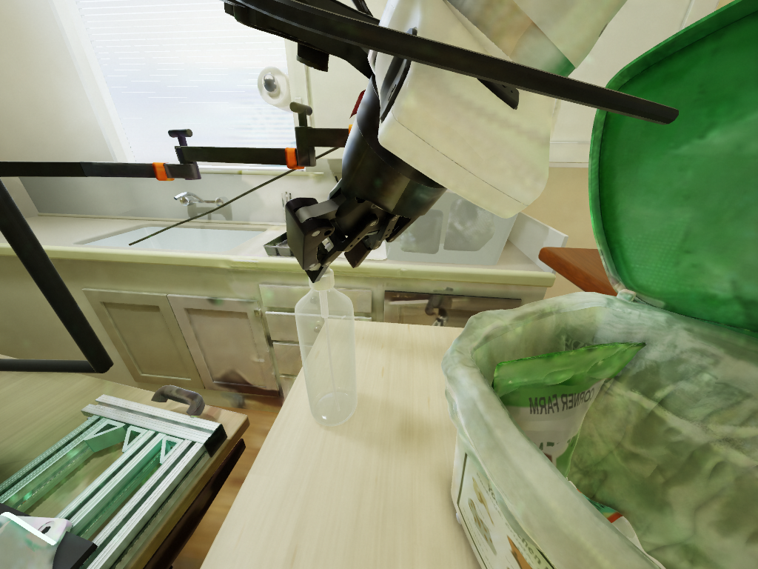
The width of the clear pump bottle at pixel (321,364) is 6.8 centimetres.
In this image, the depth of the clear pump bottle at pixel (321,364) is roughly 31.0 centimetres.
